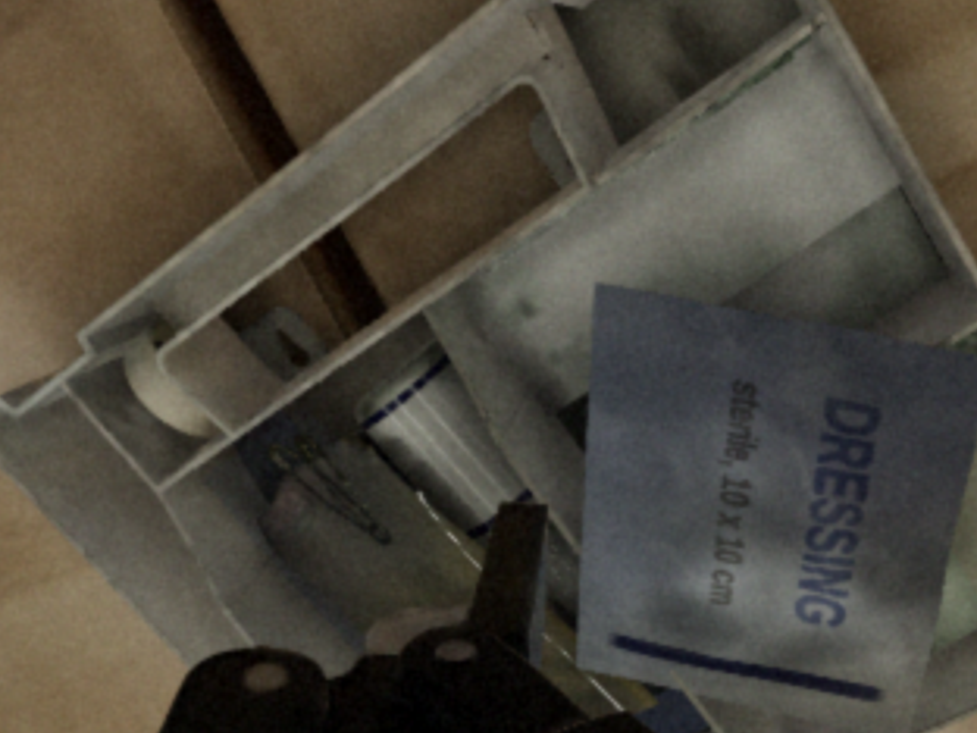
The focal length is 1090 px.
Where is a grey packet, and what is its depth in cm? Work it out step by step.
Position in the image: (749, 581)
Opposite edges: (585, 471), (948, 552)
Size in pixels = √((948 − 585)² + (552 − 471)²) = 372 px
Real size ≈ 8.3 cm
Distance = focal length × real size / size in pixels = 1090 × 8.3 / 372 = 24.3 cm
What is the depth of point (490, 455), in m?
0.27
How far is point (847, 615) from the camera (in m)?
0.25
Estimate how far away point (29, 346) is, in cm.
30.7
